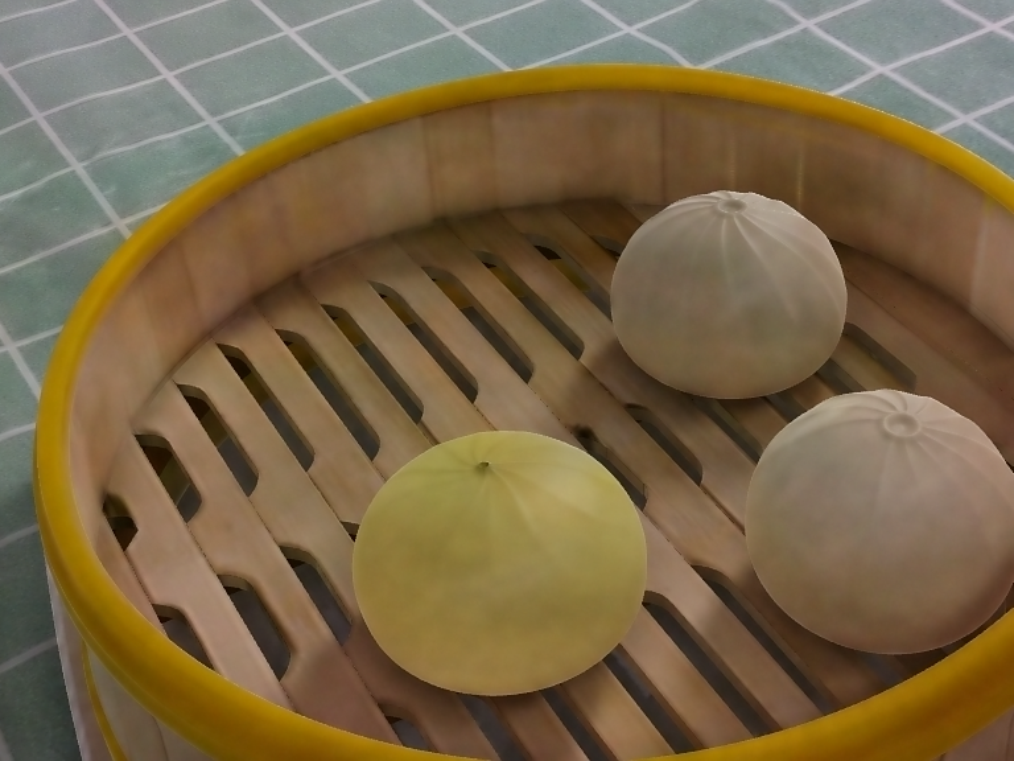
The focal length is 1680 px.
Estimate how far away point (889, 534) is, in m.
0.29
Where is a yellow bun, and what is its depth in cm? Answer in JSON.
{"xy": [519, 517], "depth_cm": 29.6}
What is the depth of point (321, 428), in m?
0.38
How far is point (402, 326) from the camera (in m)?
0.41
